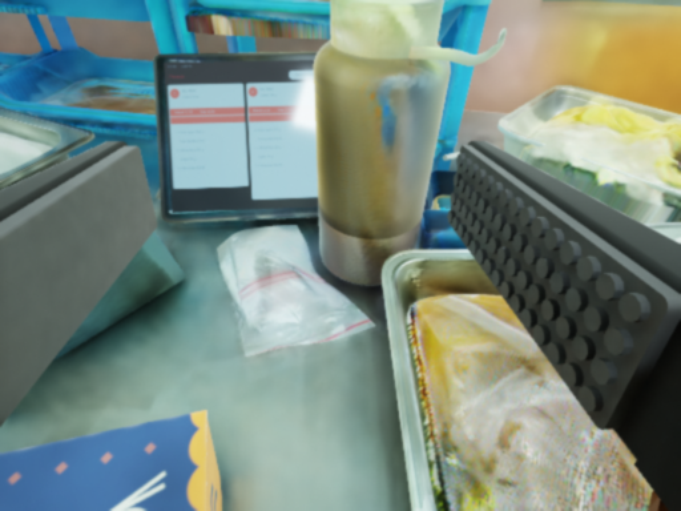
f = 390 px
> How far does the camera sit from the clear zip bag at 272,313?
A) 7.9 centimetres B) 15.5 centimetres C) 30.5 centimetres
C)
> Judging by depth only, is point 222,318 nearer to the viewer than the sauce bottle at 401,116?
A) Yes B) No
B)
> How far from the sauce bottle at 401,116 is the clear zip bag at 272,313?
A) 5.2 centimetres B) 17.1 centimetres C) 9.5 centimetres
B)
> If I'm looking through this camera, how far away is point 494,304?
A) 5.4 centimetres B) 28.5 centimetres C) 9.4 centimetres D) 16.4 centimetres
B)
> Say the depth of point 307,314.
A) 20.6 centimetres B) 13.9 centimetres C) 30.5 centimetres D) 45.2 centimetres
C)
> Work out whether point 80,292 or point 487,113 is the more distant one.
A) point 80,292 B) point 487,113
B)
